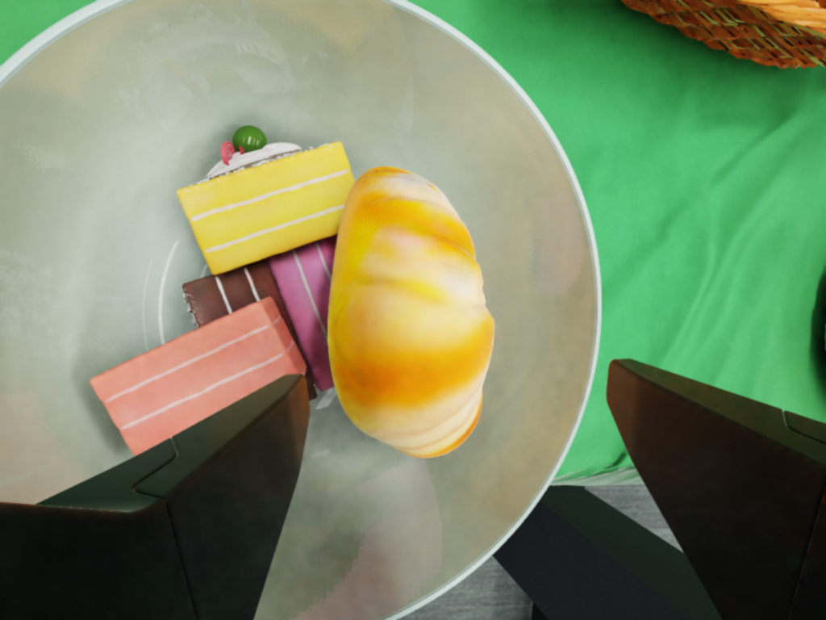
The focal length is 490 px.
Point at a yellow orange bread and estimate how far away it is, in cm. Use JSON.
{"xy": [430, 393], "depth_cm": 14.0}
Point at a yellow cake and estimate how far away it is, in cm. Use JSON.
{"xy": [269, 180], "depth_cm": 18.2}
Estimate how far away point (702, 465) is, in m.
0.076
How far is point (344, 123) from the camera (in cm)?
20.1
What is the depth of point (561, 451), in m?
0.177
